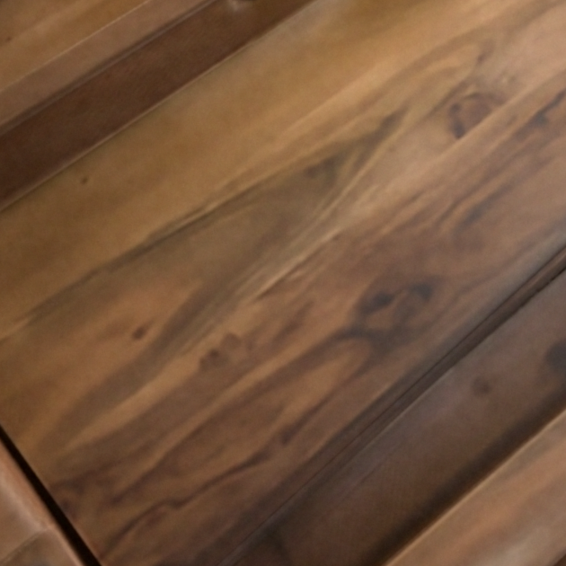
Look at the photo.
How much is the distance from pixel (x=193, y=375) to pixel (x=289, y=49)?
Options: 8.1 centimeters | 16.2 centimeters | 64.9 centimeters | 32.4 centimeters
16.2 centimeters
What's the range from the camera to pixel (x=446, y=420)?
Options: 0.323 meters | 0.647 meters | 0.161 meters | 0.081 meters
0.323 meters
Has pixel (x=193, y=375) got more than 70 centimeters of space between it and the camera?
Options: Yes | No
No
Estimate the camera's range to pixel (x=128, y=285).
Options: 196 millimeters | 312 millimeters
312 millimeters
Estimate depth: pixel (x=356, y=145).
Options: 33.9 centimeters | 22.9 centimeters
33.9 centimeters
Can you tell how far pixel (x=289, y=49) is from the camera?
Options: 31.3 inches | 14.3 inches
14.3 inches
